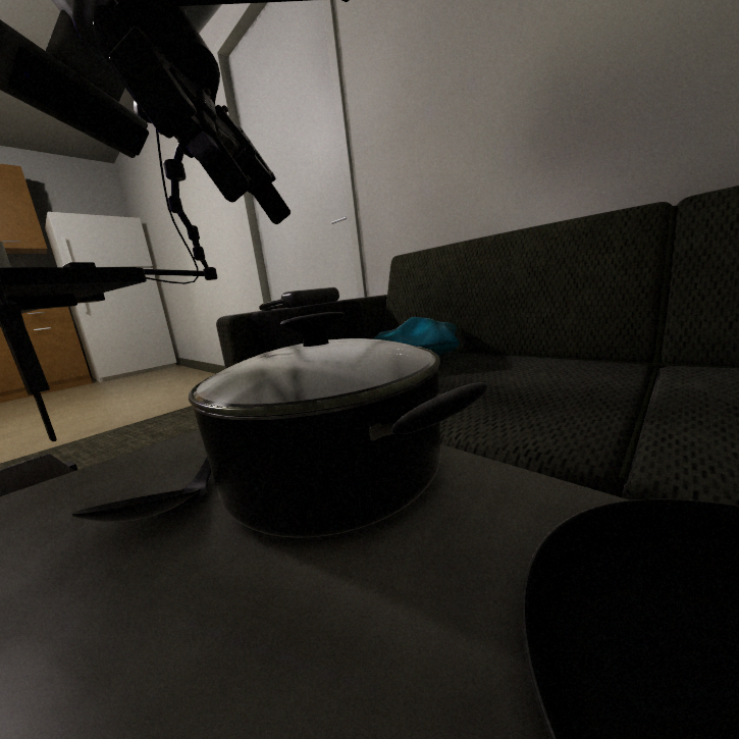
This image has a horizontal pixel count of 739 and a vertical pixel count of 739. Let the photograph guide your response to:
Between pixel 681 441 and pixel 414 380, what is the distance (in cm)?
38.0

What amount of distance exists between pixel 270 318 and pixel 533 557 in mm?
772

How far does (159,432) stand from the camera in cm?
181.3

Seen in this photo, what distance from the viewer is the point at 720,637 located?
0.148 metres

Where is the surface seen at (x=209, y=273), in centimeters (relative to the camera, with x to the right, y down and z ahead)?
(-42.4, -25.5, 86.4)

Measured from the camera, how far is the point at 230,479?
0.795ft

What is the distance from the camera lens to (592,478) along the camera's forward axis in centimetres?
34.9

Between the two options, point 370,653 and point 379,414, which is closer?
point 370,653

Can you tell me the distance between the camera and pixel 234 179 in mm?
238

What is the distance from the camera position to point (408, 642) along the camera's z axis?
0.166 m

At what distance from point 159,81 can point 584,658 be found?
1.286ft

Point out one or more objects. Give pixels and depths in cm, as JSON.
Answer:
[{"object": "clear glass lid", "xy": [275, 392], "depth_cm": 22.2}, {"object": "black serving spoon", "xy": [173, 497], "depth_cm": 27.7}, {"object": "big pot", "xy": [331, 463], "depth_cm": 22.0}]

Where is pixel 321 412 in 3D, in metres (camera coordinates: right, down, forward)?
(-0.031, 0.028, 0.210)

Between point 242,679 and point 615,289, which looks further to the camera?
point 615,289

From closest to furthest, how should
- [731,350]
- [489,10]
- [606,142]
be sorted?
[731,350]
[606,142]
[489,10]

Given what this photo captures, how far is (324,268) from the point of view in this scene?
1.834 m

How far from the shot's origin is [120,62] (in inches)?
8.14

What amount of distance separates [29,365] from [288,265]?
5.670ft
